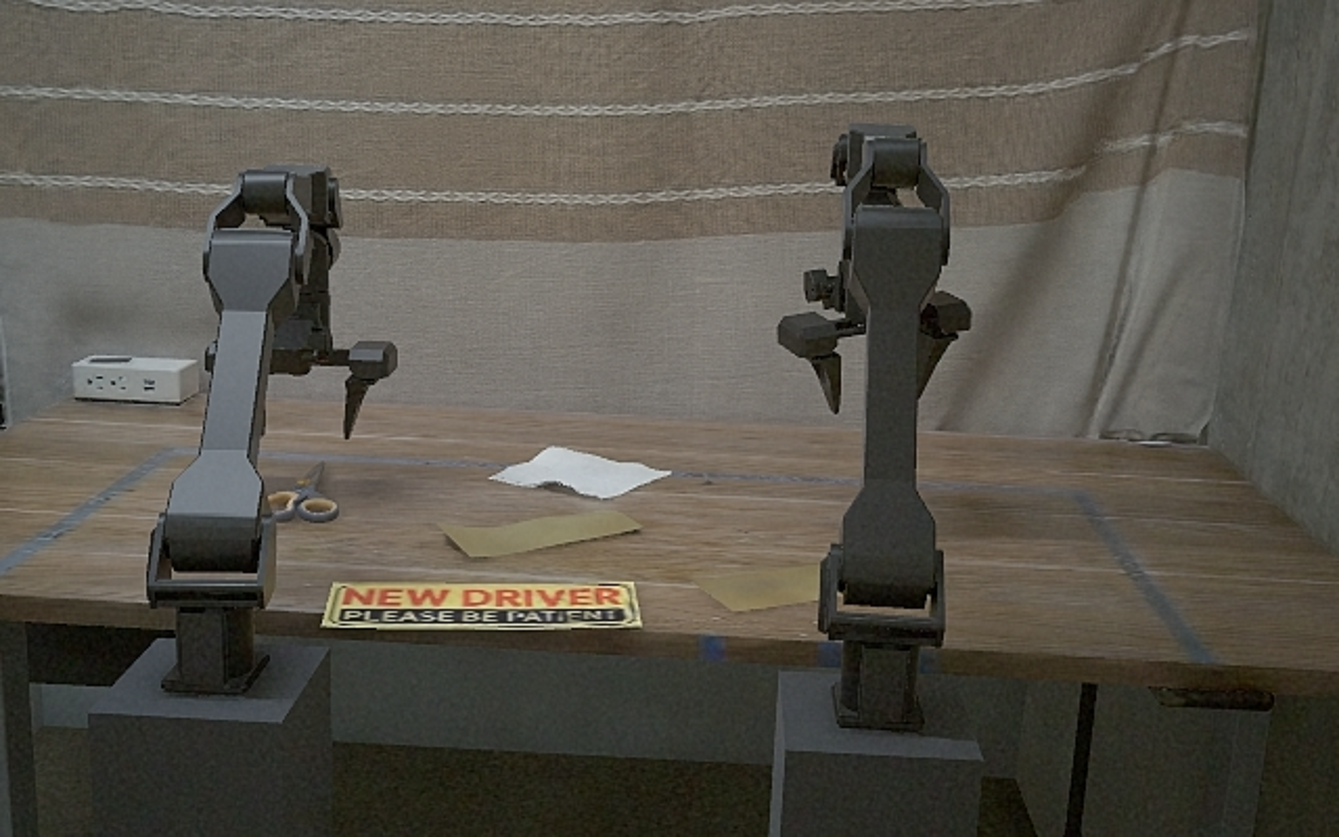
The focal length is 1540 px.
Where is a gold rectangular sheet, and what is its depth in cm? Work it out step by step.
Position in the image: (511, 534)
Edges: (454, 541), (639, 524)
Size in pixels = √((639 - 454)² + (541 - 524)²) = 186 px
Real size ≈ 19.2 cm
Distance = focal length × real size / size in pixels = 1540 × 19.2 / 186 = 159.0 cm
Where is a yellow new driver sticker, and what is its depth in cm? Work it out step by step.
Position in the image: (365, 605)
Edges: (326, 607), (637, 605)
Size in pixels = √((637 - 326)² + (607 - 605)²) = 311 px
Real size ≈ 26.5 cm
Distance = focal length × real size / size in pixels = 1540 × 26.5 / 311 = 131.2 cm
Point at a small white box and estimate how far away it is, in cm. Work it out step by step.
Position in the image: (103, 375)
Edges: (71, 377), (198, 383)
Size in pixels = √((198 - 71)² + (383 - 377)²) = 127 px
Real size ≈ 15.4 cm
Distance = focal length × real size / size in pixels = 1540 × 15.4 / 127 = 186.7 cm
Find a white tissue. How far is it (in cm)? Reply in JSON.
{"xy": [572, 465], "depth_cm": 174.9}
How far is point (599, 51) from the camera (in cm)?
188.8
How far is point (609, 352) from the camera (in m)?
1.992
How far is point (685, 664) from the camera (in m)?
2.914
